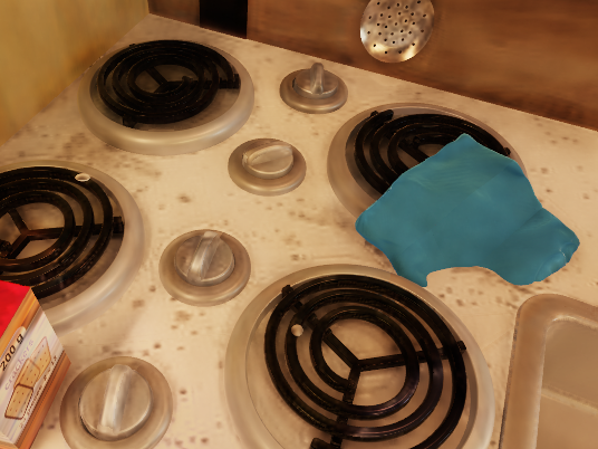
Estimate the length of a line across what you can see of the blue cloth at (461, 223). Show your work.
Physical size ≈ 9.5 cm
Edge pixels: (409, 168), (520, 285)
Size in pixels = √((520 − 409)² + (285 − 168)²) = 161 px
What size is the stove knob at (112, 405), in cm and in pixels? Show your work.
Physical size ≈ 3.4 cm
Edge pixels: (84, 424), (148, 382)
Size in pixels = √((148 − 84)² + (424 − 382)²) = 77 px
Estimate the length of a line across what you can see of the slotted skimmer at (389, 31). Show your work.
Physical size ≈ 5.1 cm
Edge pixels: (360, 31), (431, 31)
Size in pixels = 431 − 360 = 71 px
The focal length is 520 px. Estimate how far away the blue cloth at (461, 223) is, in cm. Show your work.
Depth = focal length × physical size ÷ size in pixels = 520 × 9.5 ÷ 161 = 30.7 cm
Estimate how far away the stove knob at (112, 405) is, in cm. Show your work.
Depth = focal length × physical size ÷ size in pixels = 520 × 3.4 ÷ 77 = 23.0 cm
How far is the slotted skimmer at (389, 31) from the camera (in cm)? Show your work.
Depth = focal length × physical size ÷ size in pixels = 520 × 5.1 ÷ 71 = 37.4 cm
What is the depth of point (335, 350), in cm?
26.5
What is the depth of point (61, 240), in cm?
29.2
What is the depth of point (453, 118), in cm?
36.5
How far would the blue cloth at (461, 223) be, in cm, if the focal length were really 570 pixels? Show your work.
Depth = focal length × physical size ÷ size in pixels = 570 × 9.5 ÷ 161 = 33.6 cm
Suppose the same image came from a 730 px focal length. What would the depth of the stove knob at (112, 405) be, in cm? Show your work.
Depth = focal length × physical size ÷ size in pixels = 730 × 3.4 ÷ 77 = 32.2 cm
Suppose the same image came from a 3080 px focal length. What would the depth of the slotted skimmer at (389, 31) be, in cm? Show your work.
Depth = focal length × physical size ÷ size in pixels = 3080 × 5.1 ÷ 71 = 221.2 cm
